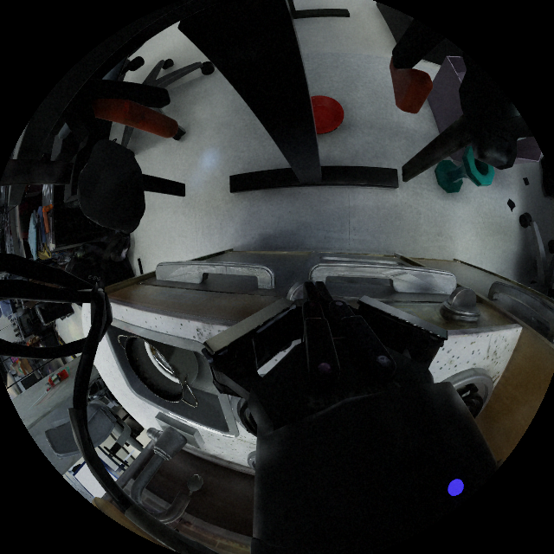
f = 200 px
[request] Can you tell me which is farther away, the desk chair near column 101, row 414 or the silver pot near column 170, row 370? Reply in plain English.
[reply] The desk chair, I'd say.
[request] The oven knob near column 464, row 303 is how far from the camera in mm? Reply in plain English.
[reply] About 159 millimetres from the camera.
[request] Depth estimate for the point at column 264, row 246, please. In mm, please. Reply in plain English.
[reply] It's 739 millimetres away.
